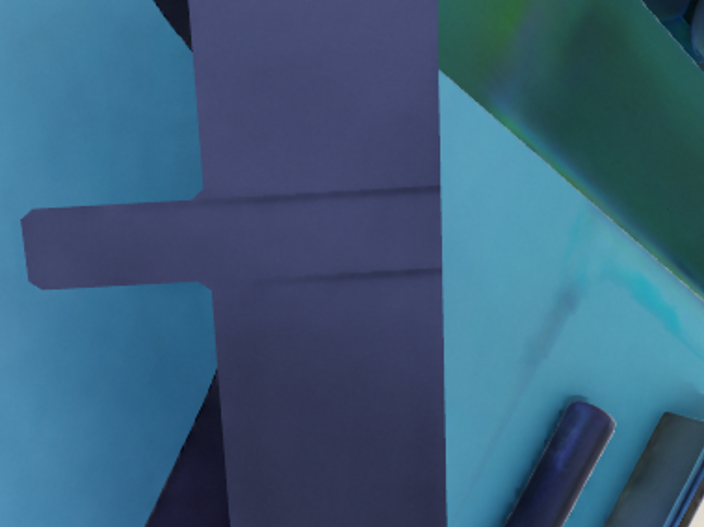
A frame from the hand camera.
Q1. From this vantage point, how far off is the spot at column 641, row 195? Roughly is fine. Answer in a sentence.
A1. The spot at column 641, row 195 appears at a camera distance of 65 centimetres.

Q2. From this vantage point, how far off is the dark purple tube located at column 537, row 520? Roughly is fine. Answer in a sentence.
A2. The dark purple tube located at column 537, row 520 appears at a camera distance of 49 centimetres.

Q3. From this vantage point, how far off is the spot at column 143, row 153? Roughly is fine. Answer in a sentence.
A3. The spot at column 143, row 153 appears at a camera distance of 38 centimetres.

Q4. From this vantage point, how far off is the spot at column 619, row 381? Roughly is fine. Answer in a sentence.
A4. The spot at column 619, row 381 appears at a camera distance of 56 centimetres.

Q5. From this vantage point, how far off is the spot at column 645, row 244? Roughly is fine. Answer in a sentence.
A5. The spot at column 645, row 244 appears at a camera distance of 65 centimetres.

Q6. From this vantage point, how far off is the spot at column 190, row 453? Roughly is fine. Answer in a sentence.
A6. The spot at column 190, row 453 appears at a camera distance of 12 centimetres.

